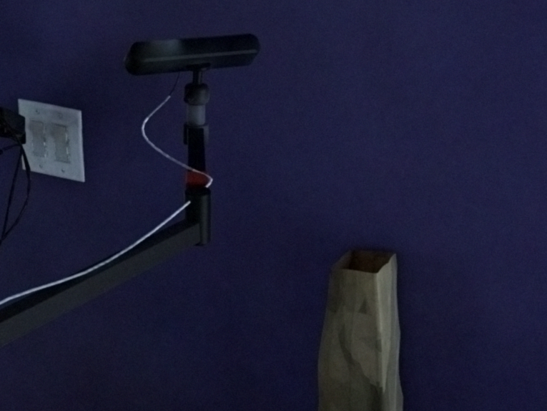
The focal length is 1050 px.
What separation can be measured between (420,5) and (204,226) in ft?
1.66

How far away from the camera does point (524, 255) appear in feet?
4.77

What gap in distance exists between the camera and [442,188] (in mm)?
1478

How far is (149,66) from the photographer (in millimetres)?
1261

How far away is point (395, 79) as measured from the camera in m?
1.46

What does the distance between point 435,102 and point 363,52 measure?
12.3 cm

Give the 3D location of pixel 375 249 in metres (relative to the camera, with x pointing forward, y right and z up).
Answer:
(1.564, 0.151, -0.065)

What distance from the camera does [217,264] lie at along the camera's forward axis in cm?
171.2

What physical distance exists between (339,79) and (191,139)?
32.1 cm

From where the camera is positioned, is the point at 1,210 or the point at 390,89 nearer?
the point at 390,89

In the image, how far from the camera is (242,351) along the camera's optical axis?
1.75m

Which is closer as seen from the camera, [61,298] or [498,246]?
[61,298]

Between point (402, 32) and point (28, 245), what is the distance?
0.83 m

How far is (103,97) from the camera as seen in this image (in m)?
1.70

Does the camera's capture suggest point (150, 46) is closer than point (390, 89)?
Yes

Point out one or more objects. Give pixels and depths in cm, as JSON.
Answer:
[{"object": "light switch", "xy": [43, 166], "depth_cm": 180.6}, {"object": "paper bag", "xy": [354, 390], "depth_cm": 148.2}]

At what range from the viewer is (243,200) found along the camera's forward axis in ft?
5.40

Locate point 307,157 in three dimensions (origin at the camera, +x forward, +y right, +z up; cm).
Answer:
(156.4, 5.1, 7.1)
